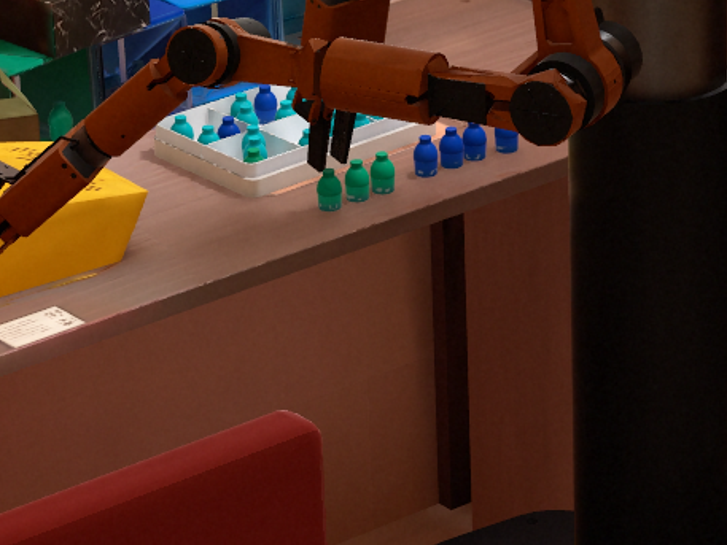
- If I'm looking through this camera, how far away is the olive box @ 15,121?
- 12.8 feet
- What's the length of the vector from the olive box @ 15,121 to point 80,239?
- 0.7 feet
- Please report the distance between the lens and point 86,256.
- 12.3 feet
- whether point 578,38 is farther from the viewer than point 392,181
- no
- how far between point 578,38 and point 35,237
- 2.7 feet
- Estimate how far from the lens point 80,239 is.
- 12.3 feet
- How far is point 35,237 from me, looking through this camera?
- 12.2 feet
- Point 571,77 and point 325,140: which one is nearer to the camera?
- point 571,77
